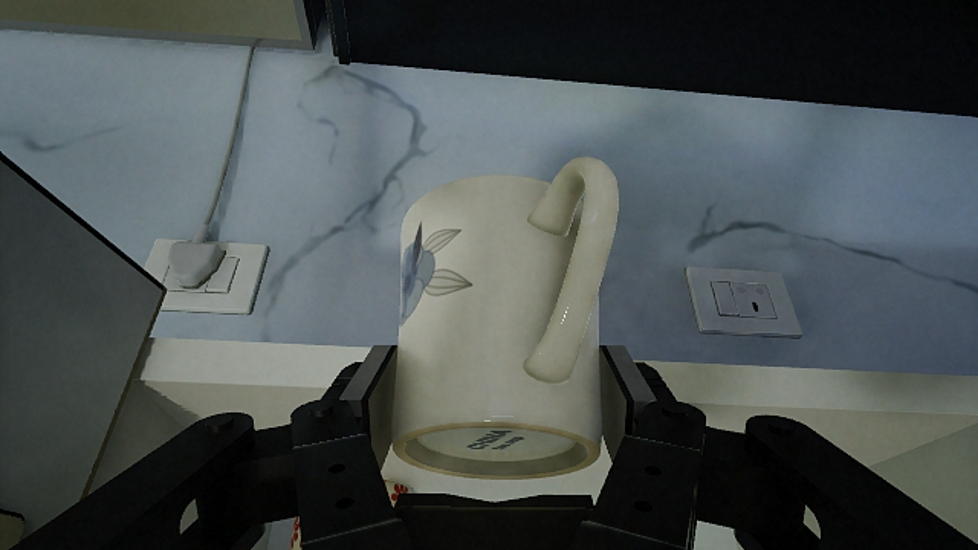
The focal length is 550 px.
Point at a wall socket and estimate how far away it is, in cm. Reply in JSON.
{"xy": [763, 291], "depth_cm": 64.8}
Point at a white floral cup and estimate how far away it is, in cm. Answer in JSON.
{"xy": [494, 252], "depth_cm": 13.8}
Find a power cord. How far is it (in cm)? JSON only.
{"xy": [187, 268], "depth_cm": 56.4}
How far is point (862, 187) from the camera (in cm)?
77.9
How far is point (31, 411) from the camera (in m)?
0.198
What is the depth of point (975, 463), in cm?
29.2
